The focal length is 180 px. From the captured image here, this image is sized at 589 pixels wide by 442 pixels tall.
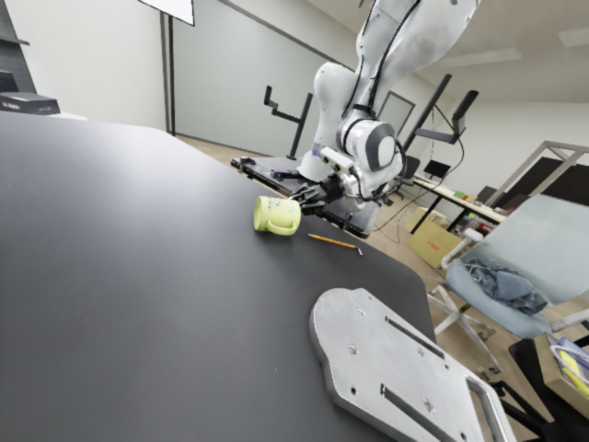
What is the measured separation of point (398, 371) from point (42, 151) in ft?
2.87

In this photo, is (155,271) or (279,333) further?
(155,271)

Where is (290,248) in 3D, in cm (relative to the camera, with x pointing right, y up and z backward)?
(-1.0, -6.5, -42.2)

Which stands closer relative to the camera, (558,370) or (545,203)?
(558,370)

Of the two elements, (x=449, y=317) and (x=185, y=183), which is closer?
(x=185, y=183)

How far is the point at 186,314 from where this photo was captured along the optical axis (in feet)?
0.77

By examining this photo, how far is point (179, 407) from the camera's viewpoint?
6.63 inches

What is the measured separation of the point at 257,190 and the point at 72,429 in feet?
1.89

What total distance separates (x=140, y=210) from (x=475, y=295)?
5.271 feet

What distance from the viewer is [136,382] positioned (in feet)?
0.57

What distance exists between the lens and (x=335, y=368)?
8.57 inches

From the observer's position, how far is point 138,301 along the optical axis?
231 millimetres

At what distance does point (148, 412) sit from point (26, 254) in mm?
271

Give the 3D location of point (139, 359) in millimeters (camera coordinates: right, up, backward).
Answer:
(-164, -147, -187)

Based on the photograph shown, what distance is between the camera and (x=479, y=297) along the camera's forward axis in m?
1.03

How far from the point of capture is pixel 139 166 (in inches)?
20.62

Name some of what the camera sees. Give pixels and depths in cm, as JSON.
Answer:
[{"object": "silver metal plate", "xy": [380, 379], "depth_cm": 22.3}, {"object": "grey chair", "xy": [540, 243], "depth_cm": 115.8}, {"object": "crumpled clothing", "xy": [489, 269], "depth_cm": 111.3}, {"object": "open carton", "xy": [556, 375], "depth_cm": 66.0}, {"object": "yellow mug", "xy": [288, 218], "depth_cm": 41.5}]

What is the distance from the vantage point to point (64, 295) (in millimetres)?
213
